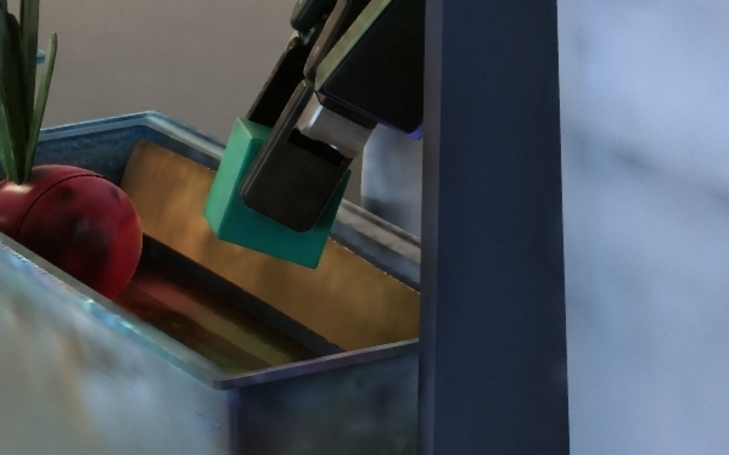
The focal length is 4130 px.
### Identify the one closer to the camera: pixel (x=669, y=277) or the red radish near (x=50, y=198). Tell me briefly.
Looks like pixel (x=669, y=277).

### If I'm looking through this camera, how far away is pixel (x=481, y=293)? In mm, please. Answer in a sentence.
It's 1011 millimeters away.

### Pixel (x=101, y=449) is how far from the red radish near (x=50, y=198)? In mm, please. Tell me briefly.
103 millimeters or so.

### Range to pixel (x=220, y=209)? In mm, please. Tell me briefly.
Looks like 1113 millimeters.

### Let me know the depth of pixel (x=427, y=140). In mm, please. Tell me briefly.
Looks like 1001 millimeters.

